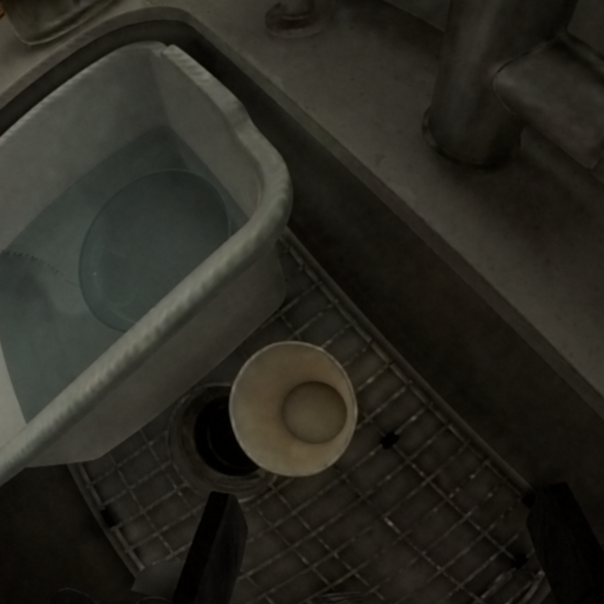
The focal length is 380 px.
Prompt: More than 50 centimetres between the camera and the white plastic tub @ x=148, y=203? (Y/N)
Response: N

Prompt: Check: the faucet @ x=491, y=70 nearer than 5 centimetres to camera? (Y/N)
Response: N

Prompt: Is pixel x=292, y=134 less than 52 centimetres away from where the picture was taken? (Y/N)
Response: Y

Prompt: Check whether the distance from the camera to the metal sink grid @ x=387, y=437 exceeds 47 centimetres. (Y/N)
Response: N

